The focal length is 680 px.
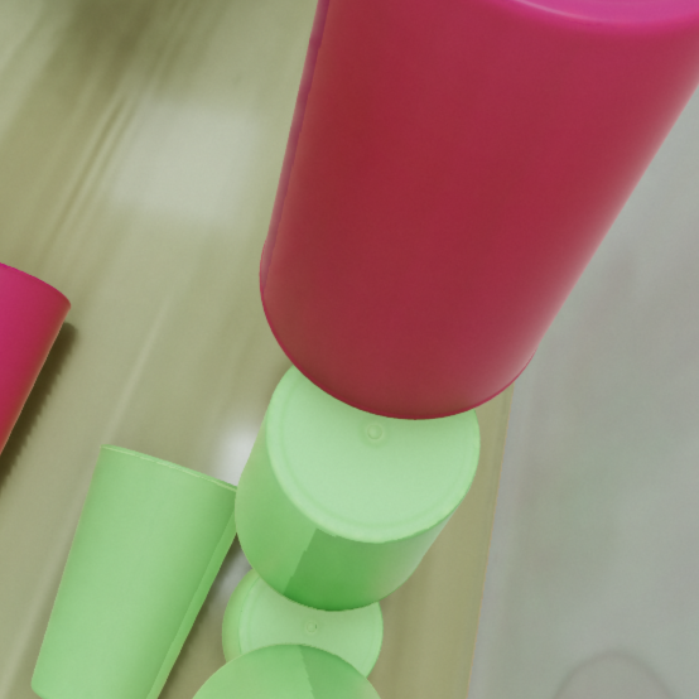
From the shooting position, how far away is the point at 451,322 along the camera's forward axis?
3.90 inches

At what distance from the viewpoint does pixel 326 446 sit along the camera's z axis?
128 millimetres

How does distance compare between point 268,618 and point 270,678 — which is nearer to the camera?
point 270,678

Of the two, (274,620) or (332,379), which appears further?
(274,620)

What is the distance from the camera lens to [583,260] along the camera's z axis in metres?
0.097

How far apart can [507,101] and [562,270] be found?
0.113ft

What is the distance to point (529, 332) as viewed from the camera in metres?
0.110

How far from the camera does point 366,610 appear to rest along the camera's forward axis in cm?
19.6

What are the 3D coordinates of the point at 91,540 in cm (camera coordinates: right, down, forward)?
(-8.7, 6.5, 22.8)

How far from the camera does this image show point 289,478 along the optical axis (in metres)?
0.124

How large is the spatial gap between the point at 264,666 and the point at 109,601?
0.087 m

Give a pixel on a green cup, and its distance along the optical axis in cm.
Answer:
[144,623], 22.2 cm

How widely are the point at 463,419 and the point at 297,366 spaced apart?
34 mm

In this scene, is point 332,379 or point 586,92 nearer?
point 586,92

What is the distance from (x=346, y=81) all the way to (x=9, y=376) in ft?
0.744

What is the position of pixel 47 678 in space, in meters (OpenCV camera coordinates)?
(-0.098, 0.107, 0.219)

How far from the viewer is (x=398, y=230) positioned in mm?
85

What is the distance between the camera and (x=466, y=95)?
6.6 cm
